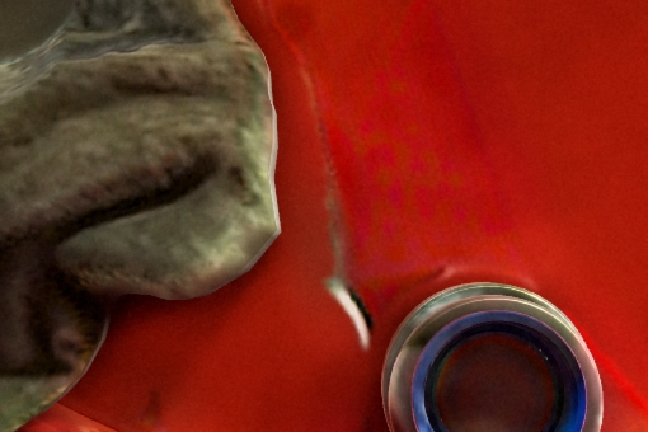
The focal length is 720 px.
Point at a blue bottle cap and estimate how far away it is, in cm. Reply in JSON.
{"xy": [488, 374], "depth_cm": 17.4}
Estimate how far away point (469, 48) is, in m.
0.207
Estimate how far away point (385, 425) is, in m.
0.201
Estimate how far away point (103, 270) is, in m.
0.177
